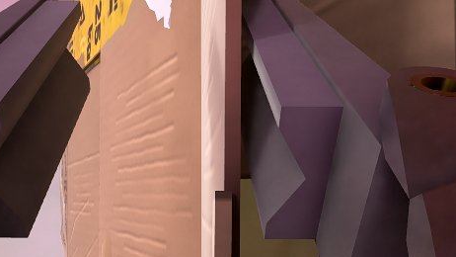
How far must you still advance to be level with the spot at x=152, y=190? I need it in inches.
approx. 3.0 in
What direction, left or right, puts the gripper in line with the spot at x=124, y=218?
left
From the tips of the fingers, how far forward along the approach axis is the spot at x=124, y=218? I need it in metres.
approx. 0.099 m
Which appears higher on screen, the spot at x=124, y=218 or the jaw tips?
the jaw tips
